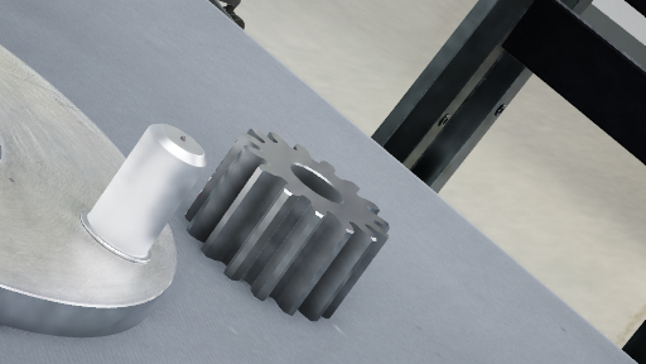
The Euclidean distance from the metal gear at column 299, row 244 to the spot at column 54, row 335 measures 93 mm.
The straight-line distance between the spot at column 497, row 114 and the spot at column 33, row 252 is 627 mm.
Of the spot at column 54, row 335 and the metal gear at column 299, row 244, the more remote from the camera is the metal gear at column 299, row 244.
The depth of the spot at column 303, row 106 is 667 mm.
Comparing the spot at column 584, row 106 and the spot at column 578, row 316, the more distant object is the spot at column 584, row 106.
